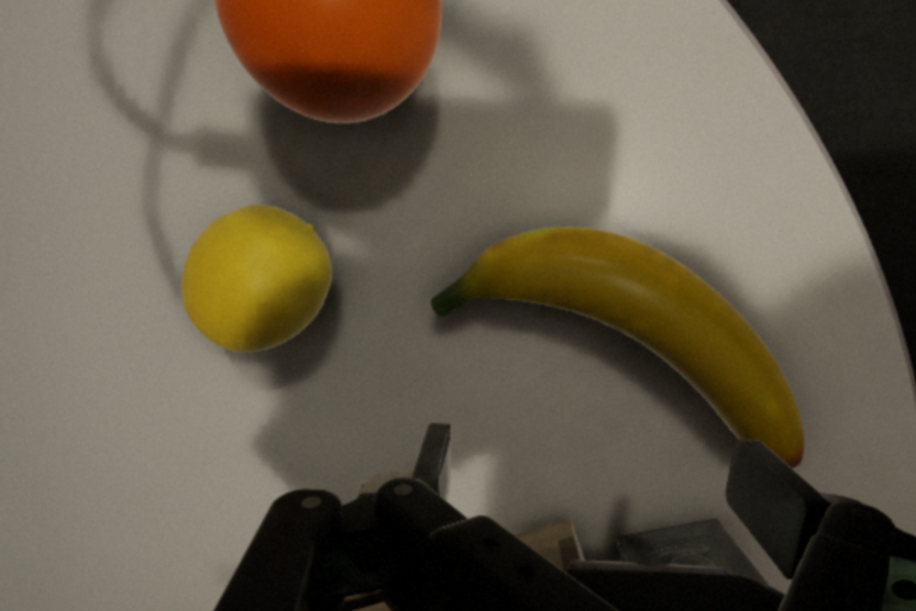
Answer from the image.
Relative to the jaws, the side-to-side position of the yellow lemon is 12 centimeters to the left.
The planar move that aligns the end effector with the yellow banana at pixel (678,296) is 4 centimeters to the right and 4 centimeters up.
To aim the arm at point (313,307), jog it 10 centimeters to the left and 4 centimeters up.
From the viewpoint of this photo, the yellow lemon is 18 centimeters away.
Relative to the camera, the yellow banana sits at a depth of 20 centimeters.
